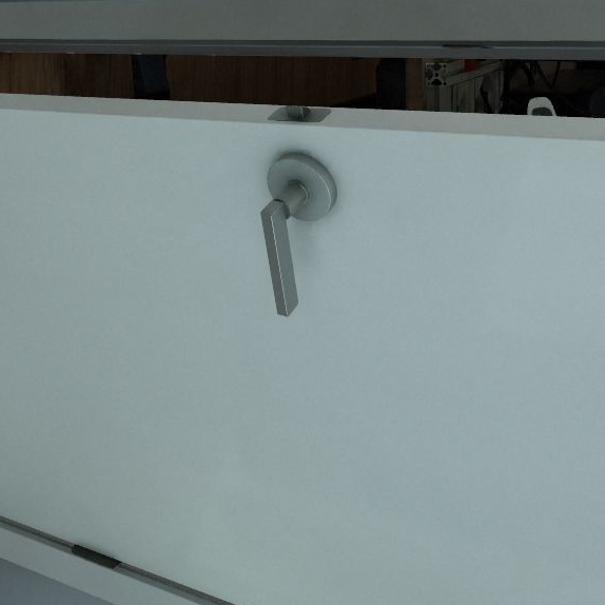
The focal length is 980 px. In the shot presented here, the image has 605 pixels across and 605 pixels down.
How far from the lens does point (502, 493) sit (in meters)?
1.016

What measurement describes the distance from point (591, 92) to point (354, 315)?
1004mm

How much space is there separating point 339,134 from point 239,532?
2.258 feet

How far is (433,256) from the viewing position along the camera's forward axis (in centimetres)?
86.5

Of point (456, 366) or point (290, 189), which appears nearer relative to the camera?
point (290, 189)

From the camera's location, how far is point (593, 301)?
808 millimetres

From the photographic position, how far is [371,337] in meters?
0.971

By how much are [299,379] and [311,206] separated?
0.829 feet

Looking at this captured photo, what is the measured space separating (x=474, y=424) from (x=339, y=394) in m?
0.152

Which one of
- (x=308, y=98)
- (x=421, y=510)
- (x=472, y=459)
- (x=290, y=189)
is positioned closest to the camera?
(x=290, y=189)

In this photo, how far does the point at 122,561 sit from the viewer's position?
1588mm

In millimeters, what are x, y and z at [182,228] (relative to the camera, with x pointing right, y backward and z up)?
(-124, -1015, 77)

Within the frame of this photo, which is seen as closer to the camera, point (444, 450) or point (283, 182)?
point (283, 182)

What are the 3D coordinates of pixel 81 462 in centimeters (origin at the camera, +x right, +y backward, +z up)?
(-32.3, -145.6, -23.2)

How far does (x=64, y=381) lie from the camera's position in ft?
4.387

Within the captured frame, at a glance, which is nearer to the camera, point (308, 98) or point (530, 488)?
point (530, 488)

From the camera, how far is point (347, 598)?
130.0 centimetres

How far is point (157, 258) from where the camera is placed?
3.506ft

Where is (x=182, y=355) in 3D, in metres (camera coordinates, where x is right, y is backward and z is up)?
(-0.140, -1.157, -0.061)

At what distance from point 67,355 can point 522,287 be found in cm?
67.7

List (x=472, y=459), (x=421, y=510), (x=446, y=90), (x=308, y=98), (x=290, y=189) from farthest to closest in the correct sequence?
1. (x=308, y=98)
2. (x=446, y=90)
3. (x=421, y=510)
4. (x=472, y=459)
5. (x=290, y=189)

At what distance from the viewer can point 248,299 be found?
103.2cm

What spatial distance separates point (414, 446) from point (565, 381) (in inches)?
8.47
